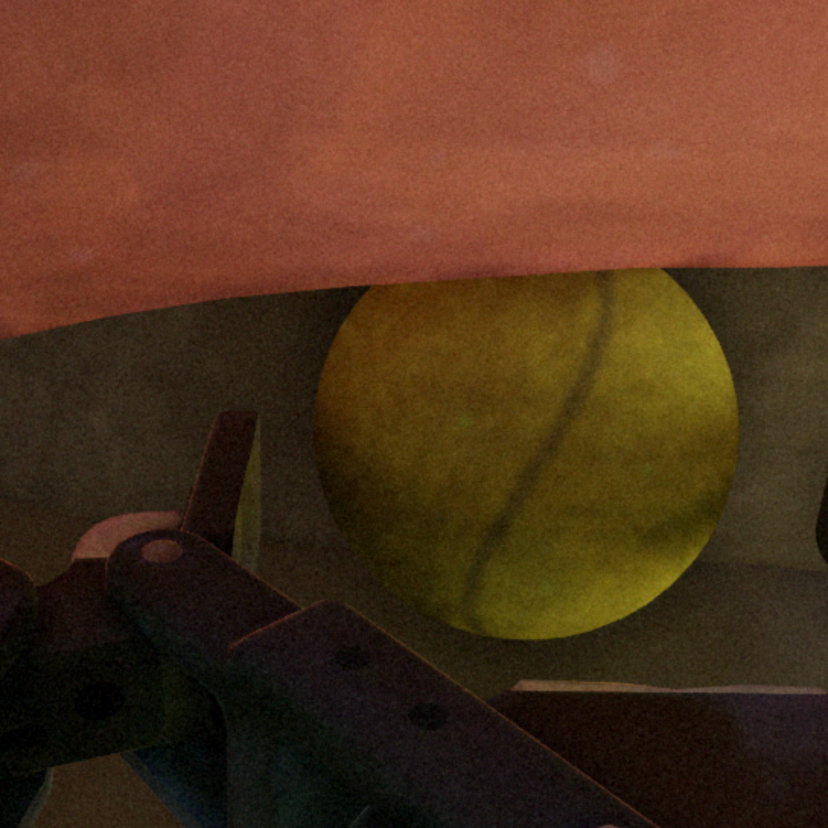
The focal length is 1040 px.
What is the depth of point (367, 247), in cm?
8.5
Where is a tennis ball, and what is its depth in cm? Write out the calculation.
Position in the image: (461, 388)
Edges: (318, 471), (737, 443)
Apparent size = √((737 − 318)² + (471 − 443)²) = 420 px
Actual size ≈ 5.9 cm
Depth = focal length × actual size / apparent size = 1040 × 5.9 / 420 = 14.6 cm
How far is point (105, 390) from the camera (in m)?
0.21
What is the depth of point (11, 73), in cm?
6.9
